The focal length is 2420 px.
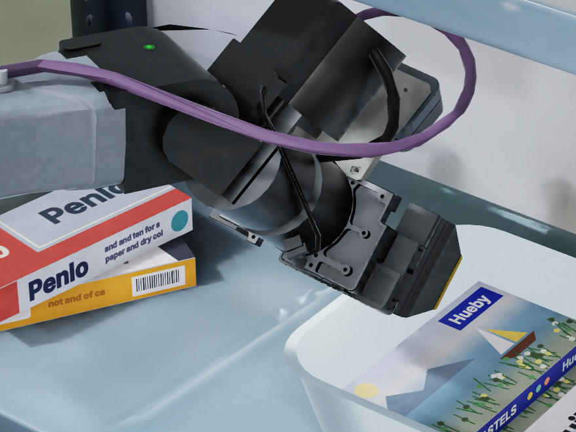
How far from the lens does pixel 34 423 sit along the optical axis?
1.44 meters

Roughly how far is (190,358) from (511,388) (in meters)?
0.21

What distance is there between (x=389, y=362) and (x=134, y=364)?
0.548 feet

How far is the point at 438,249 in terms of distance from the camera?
1.35m

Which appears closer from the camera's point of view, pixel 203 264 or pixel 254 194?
pixel 254 194

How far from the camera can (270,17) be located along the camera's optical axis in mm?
1256

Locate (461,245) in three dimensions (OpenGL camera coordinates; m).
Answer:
(0.108, -0.019, -1.507)

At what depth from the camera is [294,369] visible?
4.534 feet

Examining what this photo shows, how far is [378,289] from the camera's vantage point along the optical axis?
1341 mm

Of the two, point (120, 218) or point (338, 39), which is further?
point (120, 218)

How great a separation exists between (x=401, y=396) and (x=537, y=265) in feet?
0.47

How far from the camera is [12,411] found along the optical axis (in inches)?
57.27

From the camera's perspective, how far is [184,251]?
1562 millimetres

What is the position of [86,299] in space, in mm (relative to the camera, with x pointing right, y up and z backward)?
(-128, -53, -1540)

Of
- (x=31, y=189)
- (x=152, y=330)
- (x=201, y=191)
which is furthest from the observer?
(x=152, y=330)

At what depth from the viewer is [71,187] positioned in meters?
1.19

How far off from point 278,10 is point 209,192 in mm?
102
